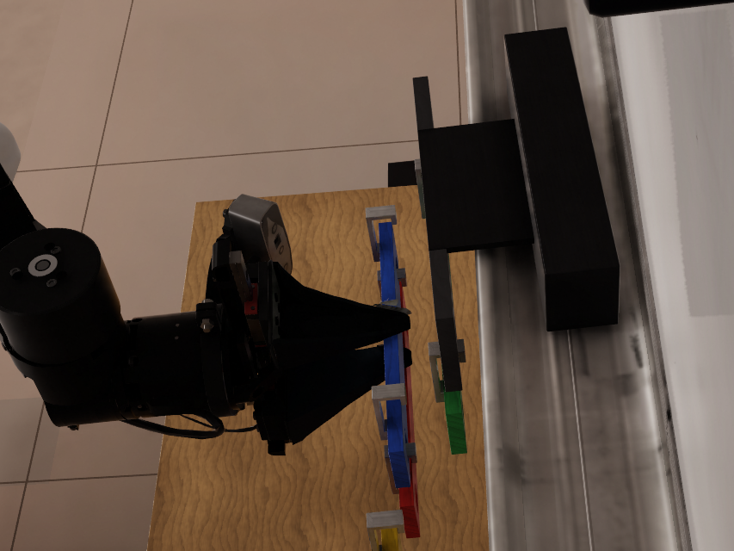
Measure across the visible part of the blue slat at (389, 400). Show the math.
Actual size: about 8.0 cm
Edges: (385, 339), (395, 486)
Apparent size = sqrt((395 - 385)^2 + (486 - 339)^2) = 147 px
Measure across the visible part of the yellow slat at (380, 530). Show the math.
Actual size: about 1.7 cm
Edges: (367, 530), (404, 530)
Apparent size = 404 - 367 = 37 px
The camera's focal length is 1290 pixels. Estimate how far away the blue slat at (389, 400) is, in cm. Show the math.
Depth = focal length * actual size / apparent size = 1290 * 8.0 / 147 = 70.2 cm
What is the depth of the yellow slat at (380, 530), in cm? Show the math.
Depth = focal length * actual size / apparent size = 1290 * 1.7 / 37 = 59.3 cm
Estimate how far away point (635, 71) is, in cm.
50.7
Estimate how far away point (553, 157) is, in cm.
58.4
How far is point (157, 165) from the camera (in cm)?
209.9
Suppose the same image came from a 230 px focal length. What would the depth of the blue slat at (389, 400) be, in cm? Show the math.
Depth = focal length * actual size / apparent size = 230 * 8.0 / 147 = 12.5 cm
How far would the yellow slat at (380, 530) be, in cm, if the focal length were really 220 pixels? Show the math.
Depth = focal length * actual size / apparent size = 220 * 1.7 / 37 = 10.1 cm
